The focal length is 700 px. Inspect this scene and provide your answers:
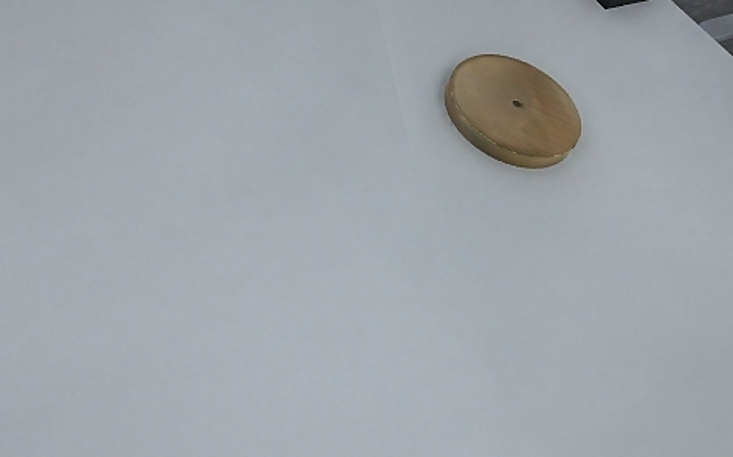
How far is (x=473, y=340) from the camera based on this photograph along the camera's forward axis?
0.343 meters

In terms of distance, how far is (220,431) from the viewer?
0.931 ft

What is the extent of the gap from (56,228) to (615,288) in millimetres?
291

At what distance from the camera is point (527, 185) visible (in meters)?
0.418

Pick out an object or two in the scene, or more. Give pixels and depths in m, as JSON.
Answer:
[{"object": "light wooden disc", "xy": [507, 98], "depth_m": 0.443}]

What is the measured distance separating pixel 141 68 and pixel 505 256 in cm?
22.6

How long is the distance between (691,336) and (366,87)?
9.26 inches

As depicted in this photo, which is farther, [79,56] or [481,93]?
[481,93]

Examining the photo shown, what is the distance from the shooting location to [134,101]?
1.213ft

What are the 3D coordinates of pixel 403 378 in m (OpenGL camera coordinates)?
(0.017, -0.068, -0.321)

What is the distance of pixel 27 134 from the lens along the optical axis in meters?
0.339

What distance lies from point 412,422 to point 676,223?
23.2 cm

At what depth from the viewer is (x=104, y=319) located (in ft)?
0.973

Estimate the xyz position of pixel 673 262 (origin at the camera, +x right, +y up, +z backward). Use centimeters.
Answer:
(18.2, -2.0, -41.5)

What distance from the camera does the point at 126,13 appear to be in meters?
0.406

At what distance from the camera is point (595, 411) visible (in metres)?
0.340

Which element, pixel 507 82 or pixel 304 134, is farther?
pixel 507 82

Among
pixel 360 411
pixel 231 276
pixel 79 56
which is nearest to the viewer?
pixel 360 411
